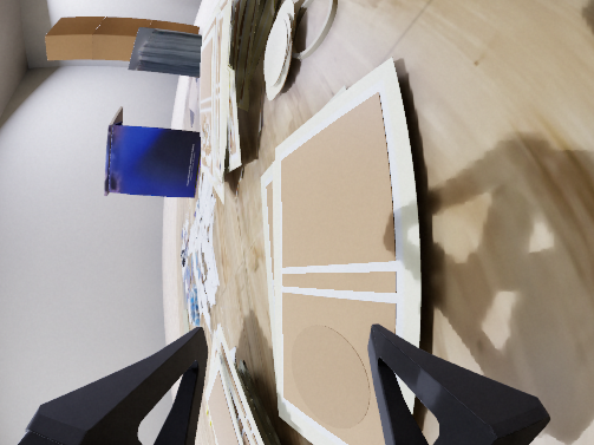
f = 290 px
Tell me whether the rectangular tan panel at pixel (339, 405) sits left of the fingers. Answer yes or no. no
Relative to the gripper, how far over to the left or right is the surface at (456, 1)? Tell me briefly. For the surface at (456, 1): 9.4 centimeters right.
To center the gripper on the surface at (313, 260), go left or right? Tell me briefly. Right!
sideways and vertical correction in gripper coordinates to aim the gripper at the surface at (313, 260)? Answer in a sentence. In gripper coordinates, pointing the fingers straight at the surface at (313, 260) calls for a shift of 2.0 centimeters right and 1.1 centimeters down.
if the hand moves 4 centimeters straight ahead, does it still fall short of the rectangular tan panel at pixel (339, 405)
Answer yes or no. no
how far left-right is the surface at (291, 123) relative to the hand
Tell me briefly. 0.5 centimeters right or so.
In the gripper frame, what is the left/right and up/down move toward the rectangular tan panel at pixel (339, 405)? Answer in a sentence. Move the gripper 3.5 centimeters right and 8.5 centimeters down.
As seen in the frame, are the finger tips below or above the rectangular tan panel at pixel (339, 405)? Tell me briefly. In the frame, the finger tips are above the rectangular tan panel at pixel (339, 405).
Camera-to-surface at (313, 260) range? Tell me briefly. 20.9 centimeters from the camera.
